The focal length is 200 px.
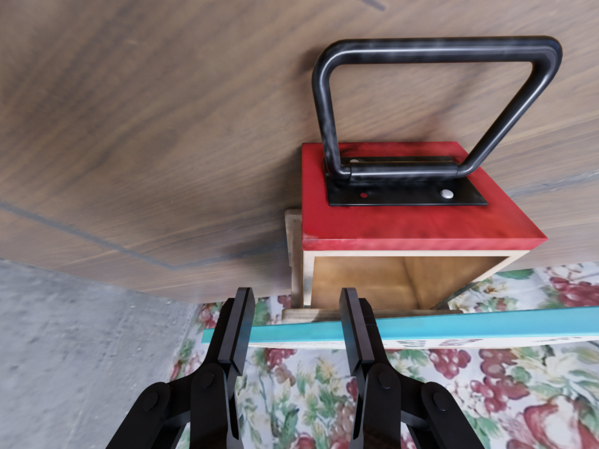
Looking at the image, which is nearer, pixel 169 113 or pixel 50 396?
pixel 169 113

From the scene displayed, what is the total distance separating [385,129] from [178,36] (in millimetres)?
131

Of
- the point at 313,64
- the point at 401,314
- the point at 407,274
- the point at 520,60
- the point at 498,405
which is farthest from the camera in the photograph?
the point at 498,405

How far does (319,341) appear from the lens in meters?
0.150

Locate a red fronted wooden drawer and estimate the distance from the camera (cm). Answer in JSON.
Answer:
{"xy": [412, 231], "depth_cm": 9.8}

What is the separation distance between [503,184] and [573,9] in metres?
0.130

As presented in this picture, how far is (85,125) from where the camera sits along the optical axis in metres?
0.142

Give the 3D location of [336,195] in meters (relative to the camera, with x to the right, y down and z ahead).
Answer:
(0.020, -0.016, 0.113)

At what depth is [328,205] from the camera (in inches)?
4.34

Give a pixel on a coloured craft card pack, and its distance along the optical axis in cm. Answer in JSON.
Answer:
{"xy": [542, 327], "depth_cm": 10.4}

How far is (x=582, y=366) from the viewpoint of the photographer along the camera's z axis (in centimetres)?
30.1

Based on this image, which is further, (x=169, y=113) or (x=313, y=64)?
(x=169, y=113)

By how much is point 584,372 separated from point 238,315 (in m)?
0.518

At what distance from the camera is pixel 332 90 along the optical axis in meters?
0.122

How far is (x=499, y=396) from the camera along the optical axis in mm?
323

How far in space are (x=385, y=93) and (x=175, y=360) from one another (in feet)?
2.406

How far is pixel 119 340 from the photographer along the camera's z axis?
470 millimetres

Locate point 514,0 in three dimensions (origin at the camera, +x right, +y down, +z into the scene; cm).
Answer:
(9.6, -10.0, 9.1)

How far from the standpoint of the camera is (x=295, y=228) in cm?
21.4
